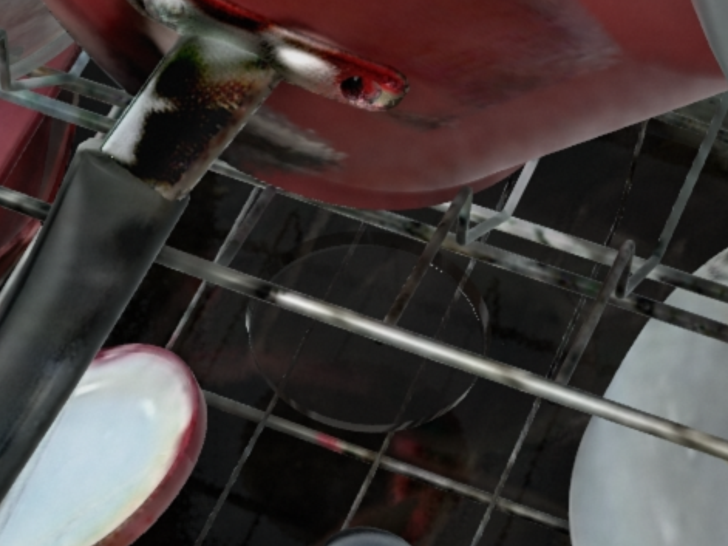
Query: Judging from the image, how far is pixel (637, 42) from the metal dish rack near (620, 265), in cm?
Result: About 5.4 cm, straight-line.
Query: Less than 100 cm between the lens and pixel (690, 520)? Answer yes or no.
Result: Yes.
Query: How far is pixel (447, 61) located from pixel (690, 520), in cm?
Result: Somewhere around 19.7 cm.
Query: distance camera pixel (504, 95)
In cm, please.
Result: Around 44.1 cm.
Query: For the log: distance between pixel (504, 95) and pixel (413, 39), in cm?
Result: About 2.1 cm, straight-line.
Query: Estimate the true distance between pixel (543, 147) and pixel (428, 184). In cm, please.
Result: Roughly 2.4 cm.
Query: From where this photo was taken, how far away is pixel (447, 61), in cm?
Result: The camera is 43.1 cm from pixel (447, 61).
